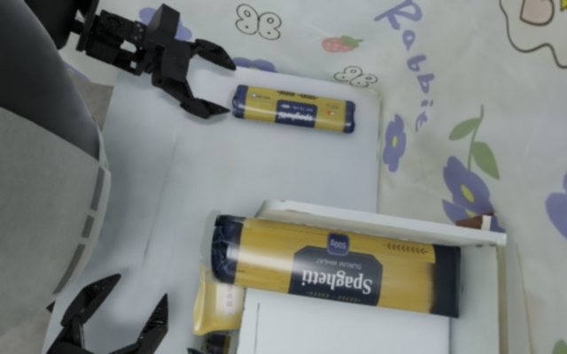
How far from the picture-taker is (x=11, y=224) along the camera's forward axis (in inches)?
9.33

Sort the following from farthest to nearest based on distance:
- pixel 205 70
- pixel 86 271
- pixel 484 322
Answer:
1. pixel 205 70
2. pixel 86 271
3. pixel 484 322

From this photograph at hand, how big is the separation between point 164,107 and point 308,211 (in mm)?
552

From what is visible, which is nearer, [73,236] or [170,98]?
[73,236]

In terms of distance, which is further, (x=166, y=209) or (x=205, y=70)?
(x=205, y=70)

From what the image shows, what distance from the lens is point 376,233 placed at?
43.5 cm

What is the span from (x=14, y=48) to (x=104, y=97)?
1.48 metres

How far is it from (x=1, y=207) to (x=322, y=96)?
711 mm

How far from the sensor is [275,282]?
1.300 feet

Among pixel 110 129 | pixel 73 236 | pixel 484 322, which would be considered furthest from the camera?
pixel 110 129

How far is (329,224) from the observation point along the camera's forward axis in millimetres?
416

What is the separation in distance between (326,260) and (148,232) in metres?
0.46

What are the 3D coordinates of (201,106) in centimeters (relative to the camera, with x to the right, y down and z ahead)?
(-15.4, -13.3, 68.8)

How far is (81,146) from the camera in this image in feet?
1.10

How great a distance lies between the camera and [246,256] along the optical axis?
39.5 cm

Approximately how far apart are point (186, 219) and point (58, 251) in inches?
16.74

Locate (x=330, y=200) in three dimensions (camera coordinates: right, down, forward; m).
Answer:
(0.103, 0.051, 0.791)

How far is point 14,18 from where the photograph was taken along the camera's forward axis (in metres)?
0.24

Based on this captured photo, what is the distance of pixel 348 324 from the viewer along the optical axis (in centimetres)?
41.6

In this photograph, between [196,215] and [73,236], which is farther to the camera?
[196,215]

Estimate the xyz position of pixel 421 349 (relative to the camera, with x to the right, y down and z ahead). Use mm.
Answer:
(158, 197, 418)

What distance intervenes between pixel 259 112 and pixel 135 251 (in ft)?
1.25

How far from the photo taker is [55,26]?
1.773 feet
